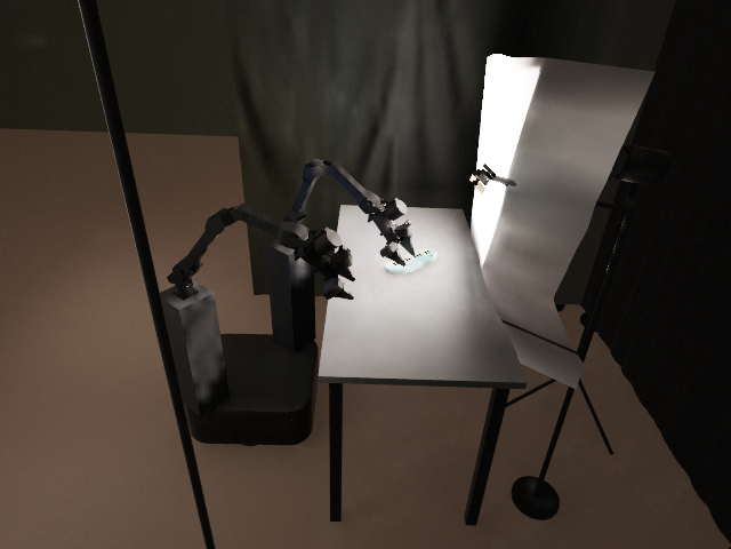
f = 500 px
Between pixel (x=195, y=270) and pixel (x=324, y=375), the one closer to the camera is pixel (x=324, y=375).
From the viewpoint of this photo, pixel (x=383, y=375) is 1.43 m away.
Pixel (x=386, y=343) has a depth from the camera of 1.55 m.
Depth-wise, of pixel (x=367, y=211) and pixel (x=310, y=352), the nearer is pixel (x=367, y=211).
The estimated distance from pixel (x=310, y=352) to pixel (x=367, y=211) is 0.79 m.
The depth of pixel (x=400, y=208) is 1.77 m.
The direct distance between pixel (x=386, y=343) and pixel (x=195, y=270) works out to 0.68 m.
